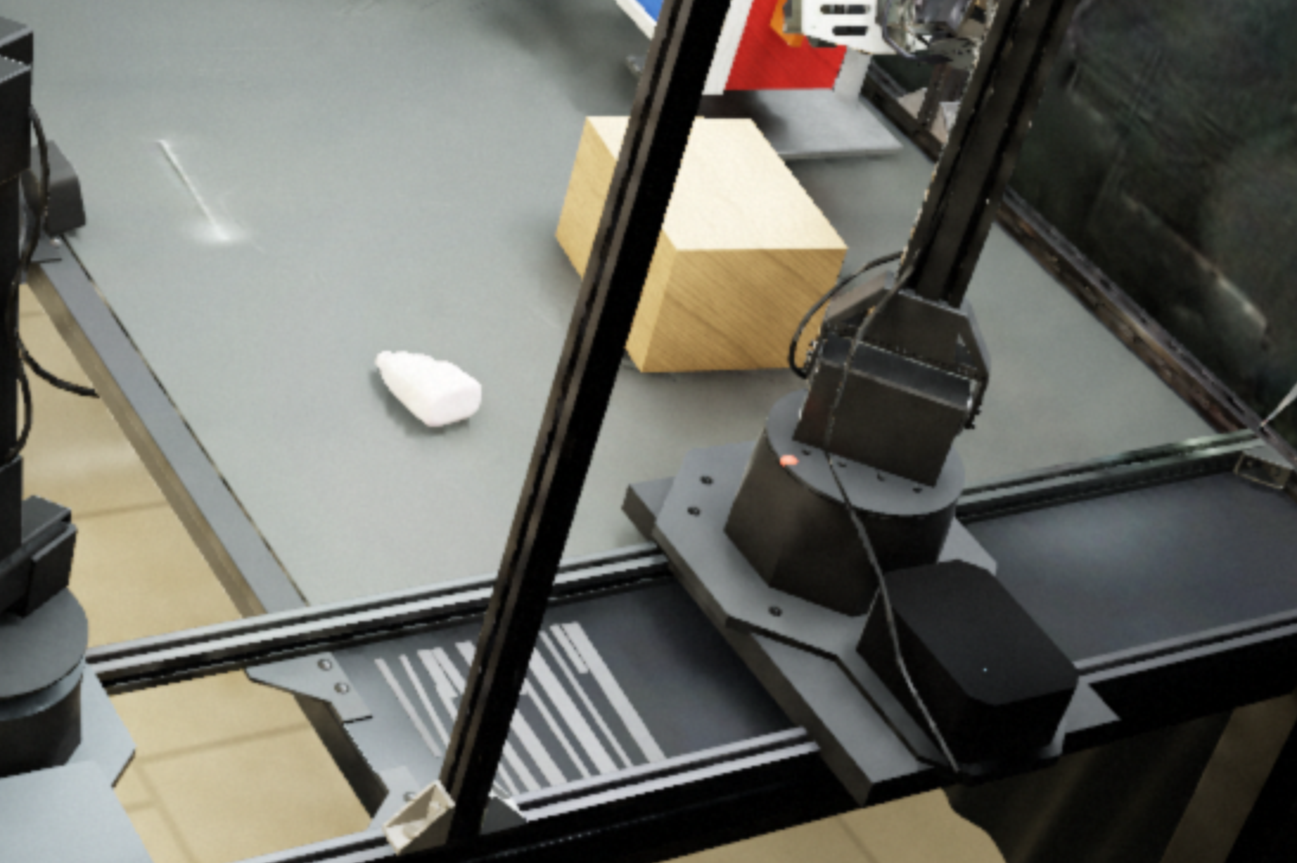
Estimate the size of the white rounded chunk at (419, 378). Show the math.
Actual size ≈ 6.5 cm
Endpoints: (388, 355), (469, 416)
Size in the image = √((469 − 388)² + (416 − 355)²) = 101 px
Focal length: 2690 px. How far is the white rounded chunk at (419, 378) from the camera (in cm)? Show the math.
Depth = focal length × actual size / size in the image = 2690 × 6.5 / 101 = 173.1 cm
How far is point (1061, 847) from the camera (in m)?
2.189
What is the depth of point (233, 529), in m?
1.558
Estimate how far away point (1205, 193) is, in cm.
194.6
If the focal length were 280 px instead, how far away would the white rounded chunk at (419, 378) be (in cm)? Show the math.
Depth = focal length × actual size / size in the image = 280 × 6.5 / 101 = 18.0 cm
